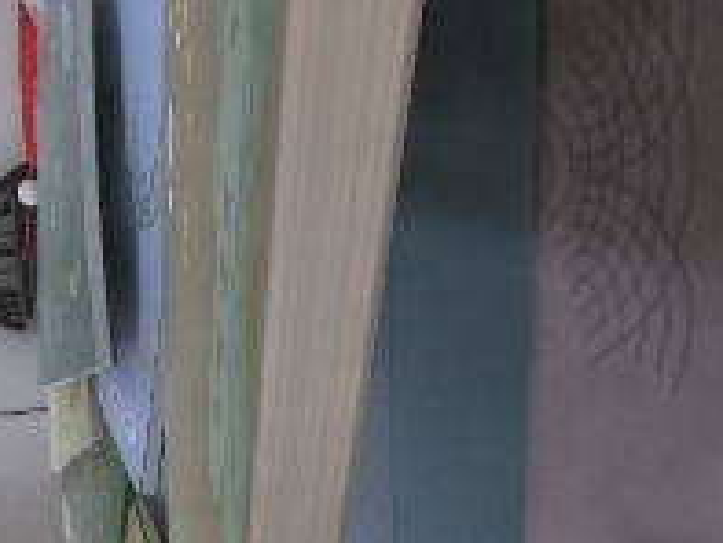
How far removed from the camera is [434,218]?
18.6 cm

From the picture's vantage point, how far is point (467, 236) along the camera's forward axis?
0.18 m

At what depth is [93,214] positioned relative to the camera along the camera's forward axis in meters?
0.33

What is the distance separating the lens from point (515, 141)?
0.541ft

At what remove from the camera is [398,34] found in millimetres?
41

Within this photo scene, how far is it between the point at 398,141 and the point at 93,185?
0.31 m

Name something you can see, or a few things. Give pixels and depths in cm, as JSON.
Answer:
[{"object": "teal book", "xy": [86, 240], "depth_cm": 33.0}, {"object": "thin book", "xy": [82, 427], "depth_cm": 42.6}, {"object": "red tassel", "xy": [31, 155], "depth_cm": 72.3}]

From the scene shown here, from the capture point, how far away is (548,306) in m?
0.16

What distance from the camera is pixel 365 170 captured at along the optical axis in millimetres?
43

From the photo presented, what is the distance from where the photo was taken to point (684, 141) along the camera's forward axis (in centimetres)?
13.4

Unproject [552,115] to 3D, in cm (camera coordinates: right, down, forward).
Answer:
(2.8, -2.4, 15.8)

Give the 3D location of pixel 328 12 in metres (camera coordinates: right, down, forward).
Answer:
(-0.002, -0.011, 0.040)
